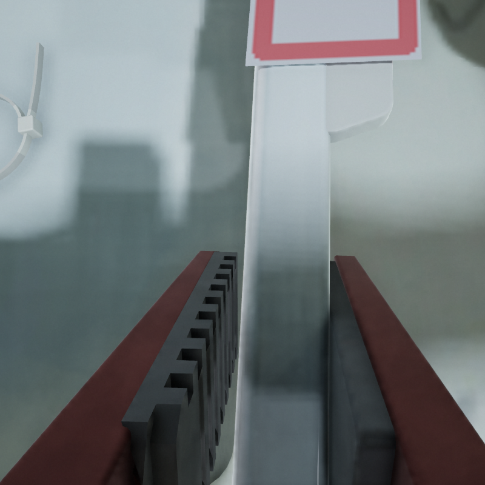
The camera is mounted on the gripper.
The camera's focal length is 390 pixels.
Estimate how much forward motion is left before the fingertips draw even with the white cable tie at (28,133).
I'd say 7.9 cm.

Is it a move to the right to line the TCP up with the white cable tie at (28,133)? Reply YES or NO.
NO

